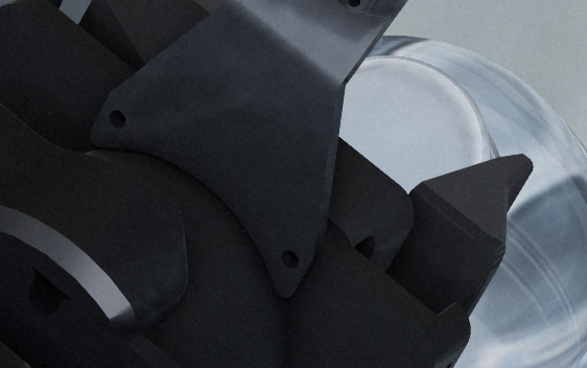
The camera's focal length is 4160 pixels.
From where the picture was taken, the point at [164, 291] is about 692 millimeters away.
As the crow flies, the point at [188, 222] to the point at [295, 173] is 20 millimeters.
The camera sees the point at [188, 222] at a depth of 716 millimeters.
